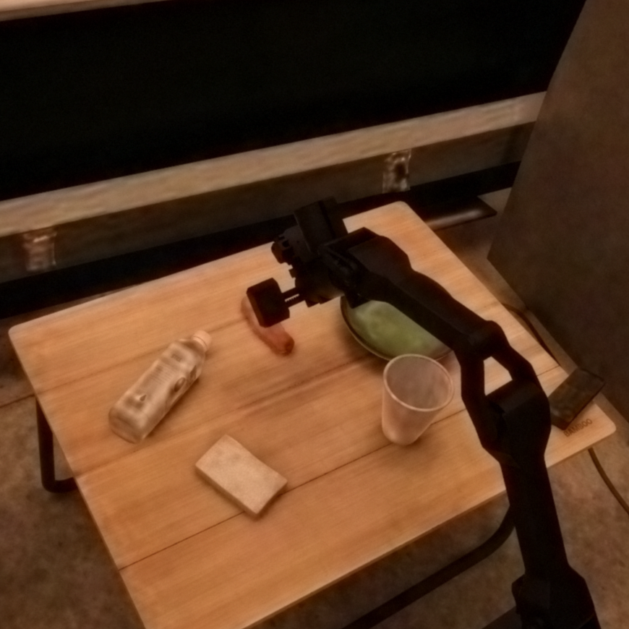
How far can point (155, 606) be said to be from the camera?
1101 millimetres

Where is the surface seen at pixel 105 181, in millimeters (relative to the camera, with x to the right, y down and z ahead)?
(-404, -257, 1666)

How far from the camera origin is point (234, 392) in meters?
1.343

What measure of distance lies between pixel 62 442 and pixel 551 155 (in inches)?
45.88

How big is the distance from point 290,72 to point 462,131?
42.1 centimetres

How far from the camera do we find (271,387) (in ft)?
4.468

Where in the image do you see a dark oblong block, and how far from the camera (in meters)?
(572,405), 1.403 meters

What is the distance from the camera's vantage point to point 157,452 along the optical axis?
49.20 inches

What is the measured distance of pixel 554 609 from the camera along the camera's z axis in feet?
3.384

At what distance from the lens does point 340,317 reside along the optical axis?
58.55 inches

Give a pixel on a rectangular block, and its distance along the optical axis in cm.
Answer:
[248, 476], 122.7 cm

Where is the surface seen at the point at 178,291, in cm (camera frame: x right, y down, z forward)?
(-23.0, -3.8, 146.7)

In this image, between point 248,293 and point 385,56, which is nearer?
point 248,293

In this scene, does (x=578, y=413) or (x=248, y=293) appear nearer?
(x=248, y=293)

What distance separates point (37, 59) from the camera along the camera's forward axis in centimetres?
152.7

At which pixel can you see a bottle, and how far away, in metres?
[145,392], 1.246 metres

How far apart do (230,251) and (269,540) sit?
1091mm

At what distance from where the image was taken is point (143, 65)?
1646 mm

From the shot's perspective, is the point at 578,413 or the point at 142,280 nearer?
the point at 578,413

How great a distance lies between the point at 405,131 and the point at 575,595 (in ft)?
3.804
